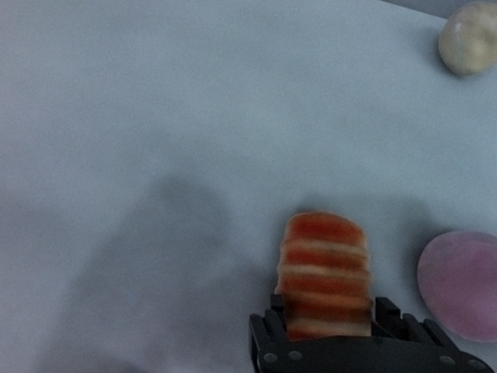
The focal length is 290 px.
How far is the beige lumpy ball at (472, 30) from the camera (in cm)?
26.8
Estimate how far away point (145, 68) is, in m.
0.308
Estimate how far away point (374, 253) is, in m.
0.226
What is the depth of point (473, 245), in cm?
19.2
